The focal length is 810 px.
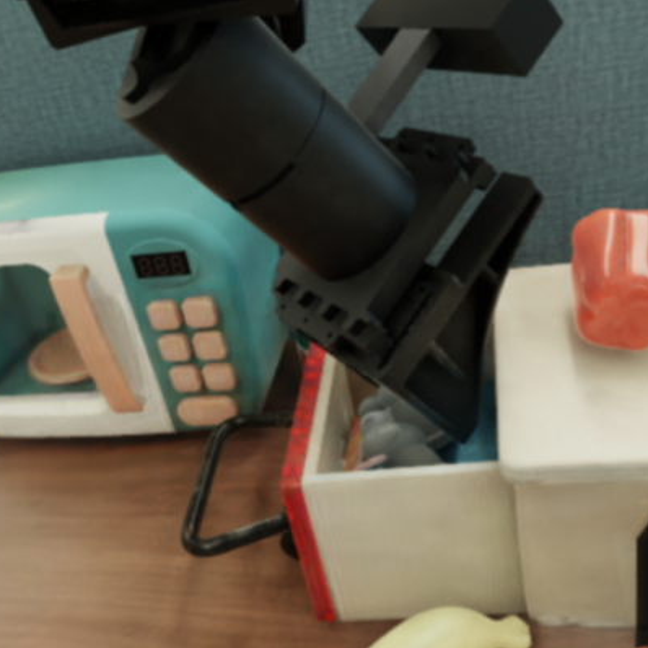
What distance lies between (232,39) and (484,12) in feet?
0.32

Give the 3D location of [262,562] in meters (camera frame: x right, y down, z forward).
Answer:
(-0.031, 0.122, 0.409)

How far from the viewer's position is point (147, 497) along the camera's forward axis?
1.540 feet

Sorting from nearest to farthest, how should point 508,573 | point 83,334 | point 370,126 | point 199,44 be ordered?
point 199,44, point 370,126, point 508,573, point 83,334

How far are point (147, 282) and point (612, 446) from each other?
0.27 m

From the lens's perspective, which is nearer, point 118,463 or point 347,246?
point 347,246

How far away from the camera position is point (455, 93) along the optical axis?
484 millimetres

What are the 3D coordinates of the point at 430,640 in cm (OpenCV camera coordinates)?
(4.3, 12.8, 32.0)

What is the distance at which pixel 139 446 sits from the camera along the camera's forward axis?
0.51m

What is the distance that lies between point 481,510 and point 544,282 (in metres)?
0.13

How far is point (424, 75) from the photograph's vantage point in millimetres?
481

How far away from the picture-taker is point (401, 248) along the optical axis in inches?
12.17

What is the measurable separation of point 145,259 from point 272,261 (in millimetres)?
103

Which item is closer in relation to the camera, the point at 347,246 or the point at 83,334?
the point at 347,246

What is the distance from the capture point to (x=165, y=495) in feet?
1.53

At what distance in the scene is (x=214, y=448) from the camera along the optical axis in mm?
427

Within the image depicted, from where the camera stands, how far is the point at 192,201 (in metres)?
0.45

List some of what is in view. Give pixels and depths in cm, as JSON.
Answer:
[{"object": "red bell pepper", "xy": [608, 266], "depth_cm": 31.9}]
